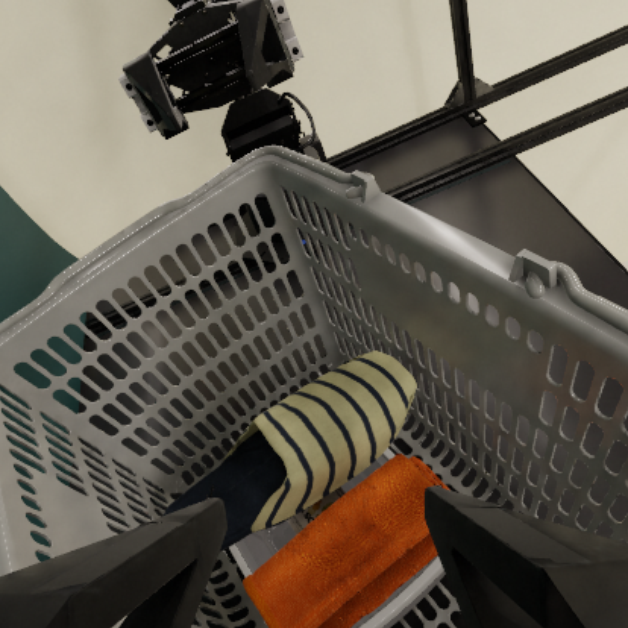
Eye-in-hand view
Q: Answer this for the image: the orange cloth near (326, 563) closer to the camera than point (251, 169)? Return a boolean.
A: True
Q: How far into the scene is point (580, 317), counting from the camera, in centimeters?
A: 25.4cm.
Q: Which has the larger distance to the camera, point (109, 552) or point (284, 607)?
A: Farther: point (284, 607)
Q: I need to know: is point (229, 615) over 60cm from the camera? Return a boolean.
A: False
